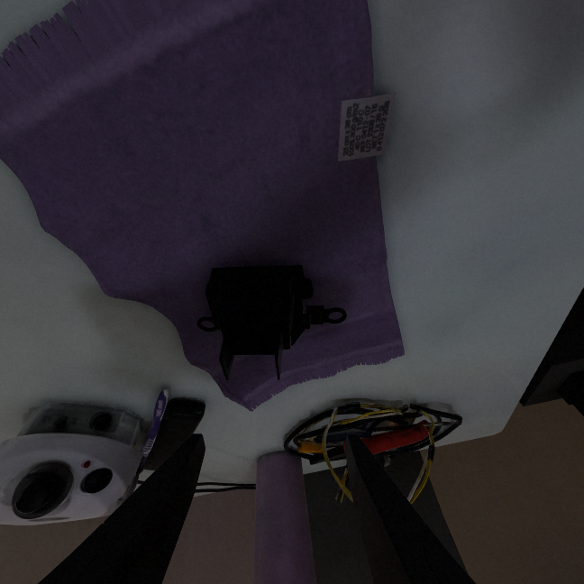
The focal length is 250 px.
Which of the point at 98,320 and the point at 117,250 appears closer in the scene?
the point at 117,250

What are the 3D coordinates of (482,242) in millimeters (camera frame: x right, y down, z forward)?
(146, -39, 190)

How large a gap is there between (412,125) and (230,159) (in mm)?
100

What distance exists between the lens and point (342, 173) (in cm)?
14.3

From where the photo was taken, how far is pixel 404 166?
146 mm

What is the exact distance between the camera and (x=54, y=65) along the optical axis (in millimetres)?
103

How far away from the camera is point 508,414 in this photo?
0.45 meters

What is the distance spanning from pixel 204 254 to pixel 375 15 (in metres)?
0.15

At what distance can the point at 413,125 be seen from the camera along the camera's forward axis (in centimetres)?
13.2

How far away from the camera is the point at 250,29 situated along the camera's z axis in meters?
0.10

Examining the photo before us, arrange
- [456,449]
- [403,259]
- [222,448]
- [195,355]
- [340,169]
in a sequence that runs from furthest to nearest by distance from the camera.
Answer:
[456,449]
[222,448]
[195,355]
[403,259]
[340,169]

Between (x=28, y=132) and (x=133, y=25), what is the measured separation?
0.07 m

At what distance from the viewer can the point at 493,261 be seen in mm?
204

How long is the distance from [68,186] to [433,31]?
0.20 metres

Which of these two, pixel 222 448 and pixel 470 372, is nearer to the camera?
pixel 470 372

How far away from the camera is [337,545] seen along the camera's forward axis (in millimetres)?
602

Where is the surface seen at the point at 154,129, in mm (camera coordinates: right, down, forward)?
(-68, -81, 122)
